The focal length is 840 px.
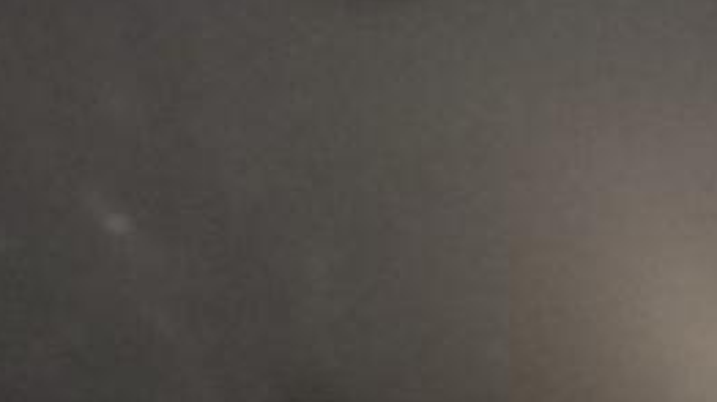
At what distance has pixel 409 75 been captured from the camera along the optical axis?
9.6cm

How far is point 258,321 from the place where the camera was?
4.23 inches

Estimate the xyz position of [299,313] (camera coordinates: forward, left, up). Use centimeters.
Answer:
(10.8, 0.8, -1.4)

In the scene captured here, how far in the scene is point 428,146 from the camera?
0.328 feet

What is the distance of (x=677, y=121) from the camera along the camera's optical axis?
10.2 centimetres

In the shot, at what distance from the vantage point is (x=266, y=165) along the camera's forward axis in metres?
0.099

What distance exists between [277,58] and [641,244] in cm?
5.2

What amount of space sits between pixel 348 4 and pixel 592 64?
2.9 cm

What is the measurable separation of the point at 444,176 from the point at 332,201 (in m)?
0.014

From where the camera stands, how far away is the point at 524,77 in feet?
0.321

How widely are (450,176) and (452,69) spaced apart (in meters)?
0.013

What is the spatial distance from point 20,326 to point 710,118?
0.088 m

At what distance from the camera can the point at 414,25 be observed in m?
0.094

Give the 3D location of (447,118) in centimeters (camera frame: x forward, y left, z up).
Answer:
(9.9, -1.0, 1.0)

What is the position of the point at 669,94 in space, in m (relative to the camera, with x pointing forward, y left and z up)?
(0.101, -0.036, 0.012)

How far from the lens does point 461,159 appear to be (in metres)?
0.101

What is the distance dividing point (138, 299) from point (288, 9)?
4.1cm

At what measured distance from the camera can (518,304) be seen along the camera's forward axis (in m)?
0.111

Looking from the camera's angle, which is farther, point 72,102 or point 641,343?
point 641,343
